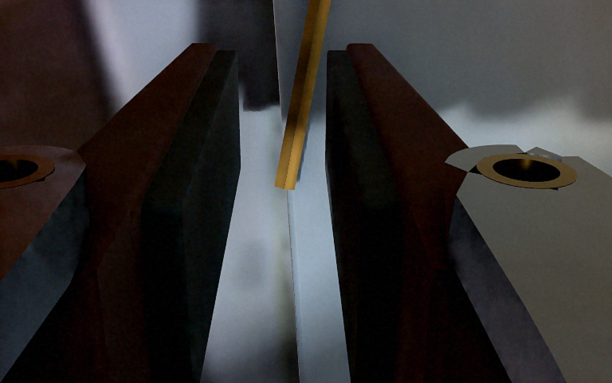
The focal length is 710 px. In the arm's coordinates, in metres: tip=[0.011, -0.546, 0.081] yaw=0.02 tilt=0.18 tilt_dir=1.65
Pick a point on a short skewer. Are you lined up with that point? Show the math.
Short skewer: at (303, 98)
Where the gripper would land: (285, 104)
Error right in the image ≈ 0.004 m
Error up in the image ≈ 0.002 m
Image right, in the arm's axes = (cos(yaw), sin(yaw)) = (cos(0.02), sin(0.02)) = (1.000, 0.020)
Image up, in the arm's axes = (-sin(yaw), cos(yaw)) = (-0.020, 1.000)
Move = error right × image right + error up × image up = 0.004 × (1.000, 0.020) + 0.002 × (-0.020, 1.000) = (0.004, 0.002) m
Target = tip + move = (0.011, -0.546) + (0.004, 0.002) = (0.015, -0.544) m
Length of the move = √(0.004² + 0.002²) = 0.004 m
Lined up (within 0.02 m)? 0.004 < 0.02, so yes
